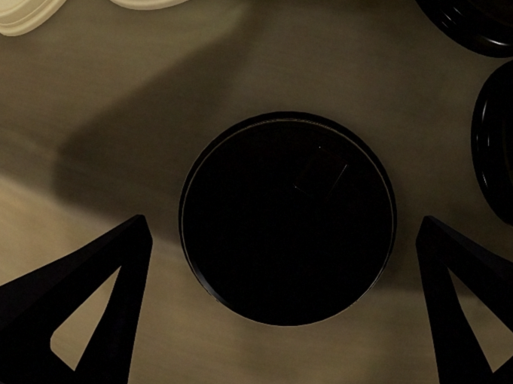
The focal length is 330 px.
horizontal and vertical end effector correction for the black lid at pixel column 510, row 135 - 11cm right; 2cm up
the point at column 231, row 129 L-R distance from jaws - 2cm left
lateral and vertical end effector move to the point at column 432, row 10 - 7cm right; 7cm up
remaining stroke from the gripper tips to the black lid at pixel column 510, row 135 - 4cm
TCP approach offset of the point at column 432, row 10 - 7cm
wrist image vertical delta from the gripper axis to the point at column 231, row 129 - 2cm up
